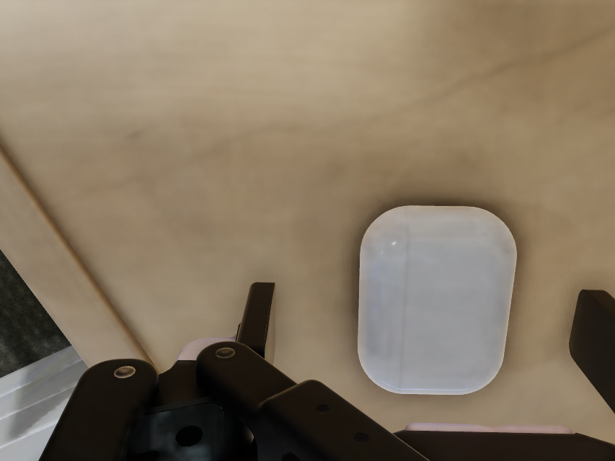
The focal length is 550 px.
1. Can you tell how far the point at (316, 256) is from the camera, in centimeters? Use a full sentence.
From the lens, the point at (316, 256) is about 17.3 centimeters away.
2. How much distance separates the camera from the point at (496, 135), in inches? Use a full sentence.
The point at (496, 135) is at a depth of 6.2 inches.
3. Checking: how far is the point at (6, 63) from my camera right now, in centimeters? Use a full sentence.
Seen from the camera, the point at (6, 63) lies at a depth of 15.8 centimeters.
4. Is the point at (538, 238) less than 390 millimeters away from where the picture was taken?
yes
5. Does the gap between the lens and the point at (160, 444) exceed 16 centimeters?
no
